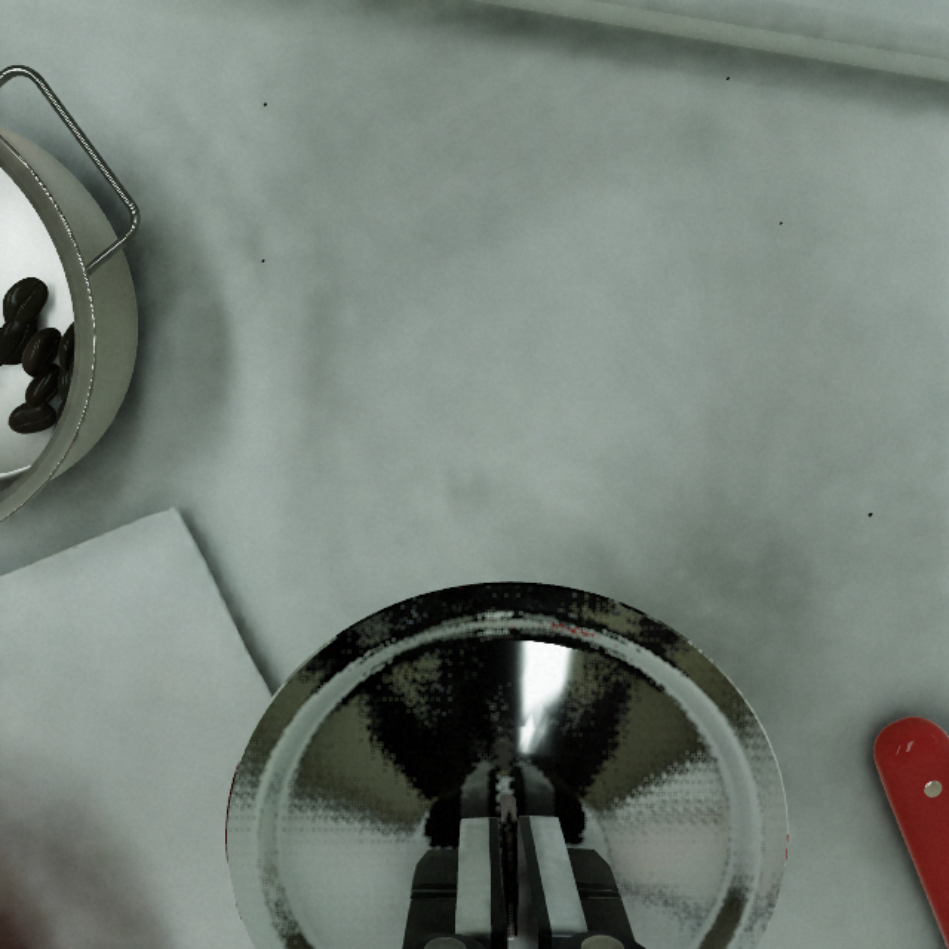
If the jaws kept going straight ahead, would they pass within 5cm of the coffee bean at [48, 390]?
Answer: No.
